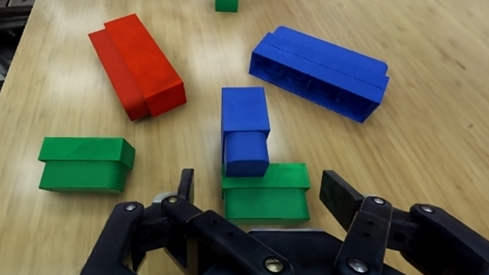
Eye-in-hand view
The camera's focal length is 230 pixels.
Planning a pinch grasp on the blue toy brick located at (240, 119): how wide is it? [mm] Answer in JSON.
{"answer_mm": 33}
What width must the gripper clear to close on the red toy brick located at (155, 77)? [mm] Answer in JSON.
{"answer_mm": 58}
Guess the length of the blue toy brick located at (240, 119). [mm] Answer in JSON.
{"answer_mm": 65}
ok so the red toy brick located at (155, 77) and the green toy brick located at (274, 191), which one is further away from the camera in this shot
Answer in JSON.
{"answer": "red toy brick"}
